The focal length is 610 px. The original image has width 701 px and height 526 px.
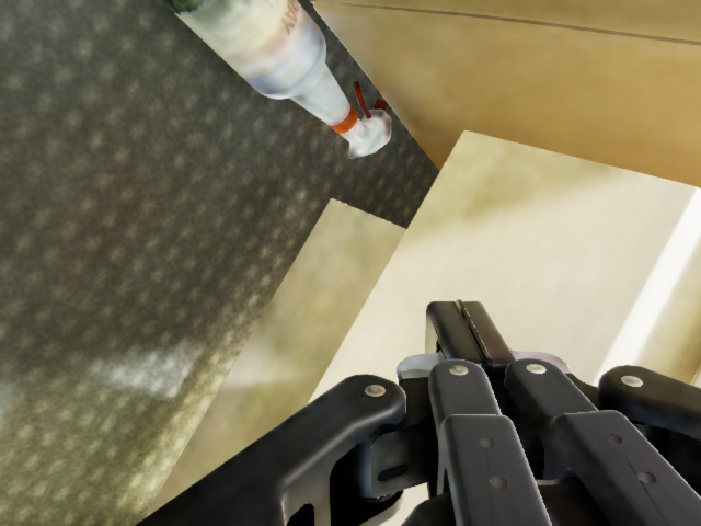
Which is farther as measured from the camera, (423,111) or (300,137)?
(300,137)

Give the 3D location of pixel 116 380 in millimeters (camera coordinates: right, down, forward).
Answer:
(-242, 122, 641)

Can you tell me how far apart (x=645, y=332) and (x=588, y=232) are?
38mm

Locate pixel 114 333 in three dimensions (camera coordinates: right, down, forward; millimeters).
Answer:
(-237, 71, 620)

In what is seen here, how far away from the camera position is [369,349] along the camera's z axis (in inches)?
9.31

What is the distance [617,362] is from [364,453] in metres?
0.105

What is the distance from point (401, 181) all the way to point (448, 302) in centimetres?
67.8

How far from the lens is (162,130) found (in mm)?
579

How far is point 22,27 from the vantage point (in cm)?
47.7

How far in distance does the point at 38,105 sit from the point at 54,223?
0.332 feet

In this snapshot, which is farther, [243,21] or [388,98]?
[388,98]

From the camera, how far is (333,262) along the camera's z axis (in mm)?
595

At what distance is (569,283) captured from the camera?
0.200 metres

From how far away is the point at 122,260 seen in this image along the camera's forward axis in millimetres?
598

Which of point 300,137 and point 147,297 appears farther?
point 300,137

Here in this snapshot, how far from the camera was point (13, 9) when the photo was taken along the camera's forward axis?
469mm

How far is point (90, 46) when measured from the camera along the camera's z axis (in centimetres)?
51.3
